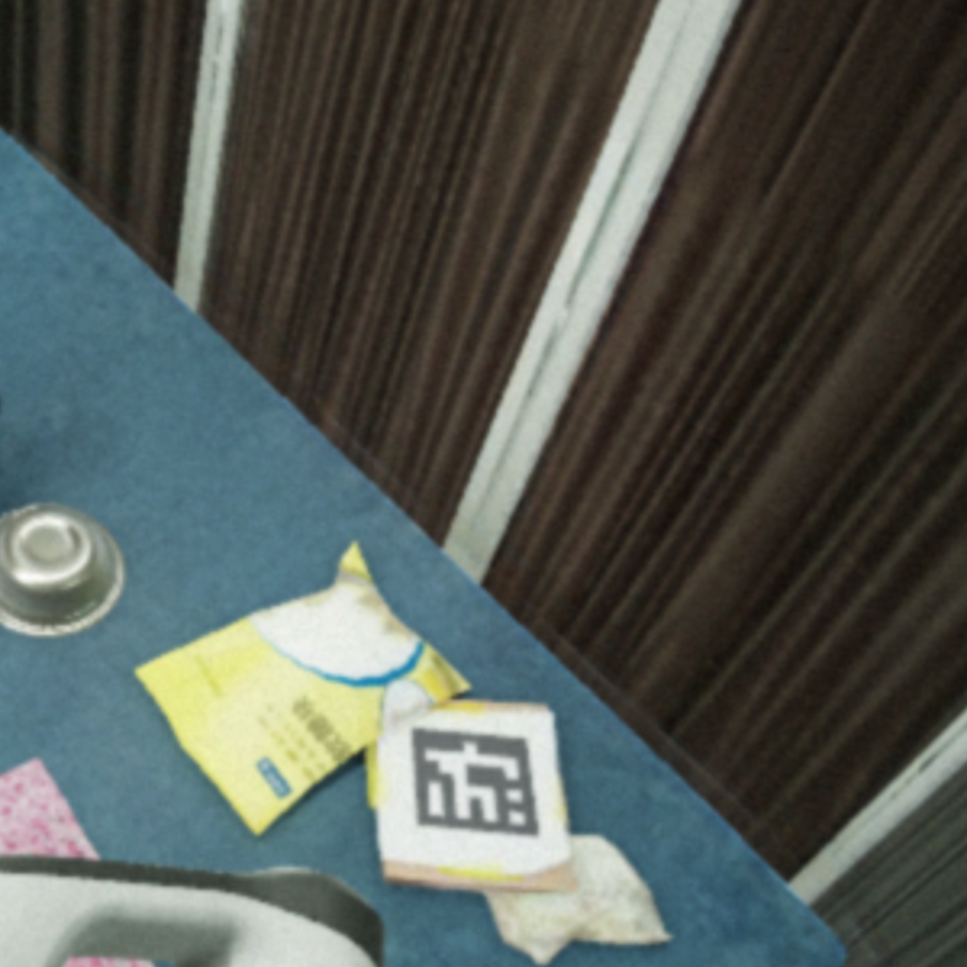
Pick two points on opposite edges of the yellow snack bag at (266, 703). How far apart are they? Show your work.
Actual size ≈ 22.1 cm
Edge pixels: (190, 756), (393, 617)
Size in the image = √((393 − 190)² + (756 − 617)²) = 246 px
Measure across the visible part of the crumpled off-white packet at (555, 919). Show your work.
Actual size ≈ 13.0 cm
Edge pixels: (506, 944), (640, 877)
Size in the image = √((640 − 506)² + (944 − 877)²) = 150 px
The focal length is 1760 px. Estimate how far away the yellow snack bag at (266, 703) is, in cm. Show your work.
Distance from the camera = focal length × actual size / size in the image = 1760 × 22.1 / 246 = 158.1 cm
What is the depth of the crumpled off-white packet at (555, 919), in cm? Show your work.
Distance from the camera = focal length × actual size / size in the image = 1760 × 13.0 / 150 = 152.5 cm
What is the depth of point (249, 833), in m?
1.468
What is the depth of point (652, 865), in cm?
150.3
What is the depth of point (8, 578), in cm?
151.7
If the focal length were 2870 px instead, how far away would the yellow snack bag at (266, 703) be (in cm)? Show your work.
Distance from the camera = focal length × actual size / size in the image = 2870 × 22.1 / 246 = 257.8 cm
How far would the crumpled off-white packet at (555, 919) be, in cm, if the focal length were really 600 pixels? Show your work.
Distance from the camera = focal length × actual size / size in the image = 600 × 13.0 / 150 = 52.0 cm
